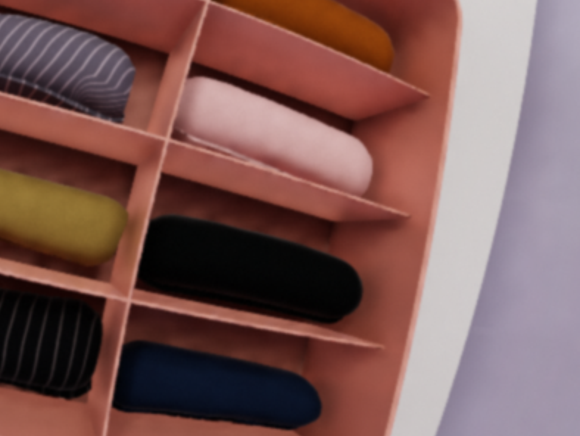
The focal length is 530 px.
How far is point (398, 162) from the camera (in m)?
0.251
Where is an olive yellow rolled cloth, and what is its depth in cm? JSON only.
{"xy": [89, 227], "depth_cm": 19.8}
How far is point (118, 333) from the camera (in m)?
0.185
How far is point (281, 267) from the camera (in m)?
0.220
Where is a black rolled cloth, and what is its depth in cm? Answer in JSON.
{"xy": [192, 265], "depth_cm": 20.5}
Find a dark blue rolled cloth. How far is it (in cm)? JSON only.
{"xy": [255, 392], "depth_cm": 23.2}
